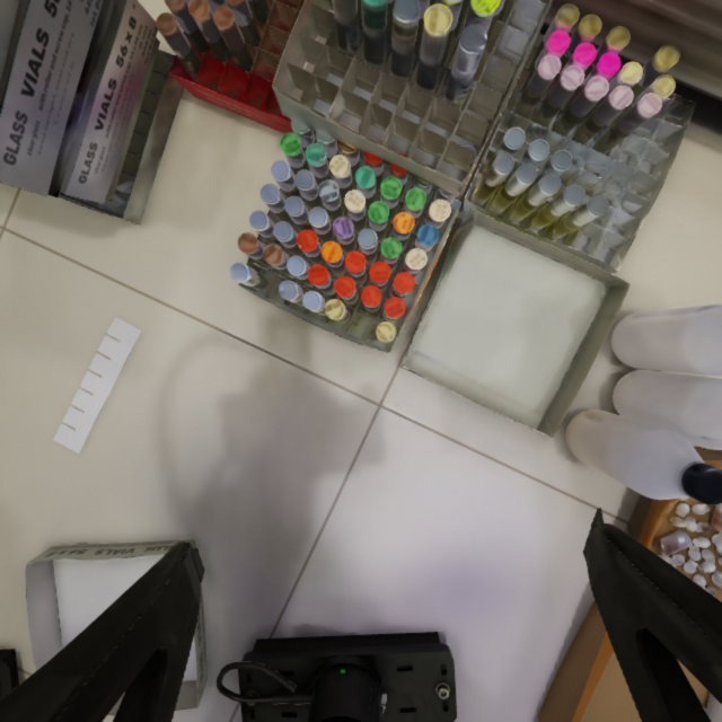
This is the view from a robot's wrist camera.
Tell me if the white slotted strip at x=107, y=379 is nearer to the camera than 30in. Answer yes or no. yes
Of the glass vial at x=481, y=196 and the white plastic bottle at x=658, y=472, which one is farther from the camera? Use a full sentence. Of the pair the white plastic bottle at x=658, y=472 and the glass vial at x=481, y=196, the one farther out is the glass vial.
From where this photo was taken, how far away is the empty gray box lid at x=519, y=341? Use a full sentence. The photo places the empty gray box lid at x=519, y=341 at a depth of 15in.
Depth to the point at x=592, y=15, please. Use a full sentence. Relative to the camera, the point at x=592, y=15 sits at a depth of 12in.
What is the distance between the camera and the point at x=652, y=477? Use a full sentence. Relative to the camera, the point at x=652, y=477 sits at a depth of 11in.
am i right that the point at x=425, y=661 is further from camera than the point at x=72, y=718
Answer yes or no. yes
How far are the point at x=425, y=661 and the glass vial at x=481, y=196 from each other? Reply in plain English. Straight-line distance, the point at x=425, y=661 to the glass vial at x=481, y=196: 17in.
